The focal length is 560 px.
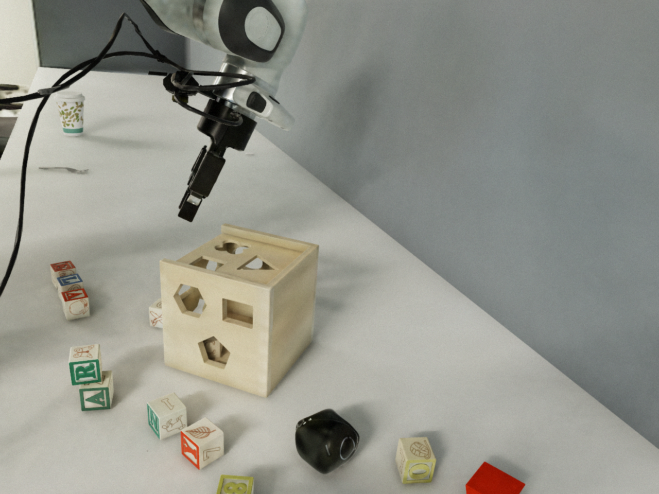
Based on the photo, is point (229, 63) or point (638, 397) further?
point (229, 63)

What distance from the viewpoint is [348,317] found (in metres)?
0.835

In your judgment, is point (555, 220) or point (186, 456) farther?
point (555, 220)

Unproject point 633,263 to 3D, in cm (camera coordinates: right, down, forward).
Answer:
(33.8, 1.8, 62.9)

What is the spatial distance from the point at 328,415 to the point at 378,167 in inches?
27.58

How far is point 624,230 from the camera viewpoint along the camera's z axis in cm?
63.5

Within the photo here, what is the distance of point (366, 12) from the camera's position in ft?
3.780

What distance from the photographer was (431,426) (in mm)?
627

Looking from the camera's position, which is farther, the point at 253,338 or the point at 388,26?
the point at 388,26

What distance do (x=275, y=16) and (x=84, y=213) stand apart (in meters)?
0.636

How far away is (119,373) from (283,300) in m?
0.222

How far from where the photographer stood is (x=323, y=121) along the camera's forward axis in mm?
1411

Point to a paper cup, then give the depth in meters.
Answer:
[71,125], 1.692 meters

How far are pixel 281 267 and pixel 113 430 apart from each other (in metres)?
0.252

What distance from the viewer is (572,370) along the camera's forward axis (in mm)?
726

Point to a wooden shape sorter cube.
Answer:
(257, 332)

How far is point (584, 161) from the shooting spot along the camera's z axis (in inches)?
26.68

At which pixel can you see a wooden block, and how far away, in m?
[205, 444], 0.538 m

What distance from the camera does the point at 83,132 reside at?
1739 mm

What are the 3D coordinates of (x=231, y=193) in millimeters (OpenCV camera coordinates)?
(-229, -125, 1321)
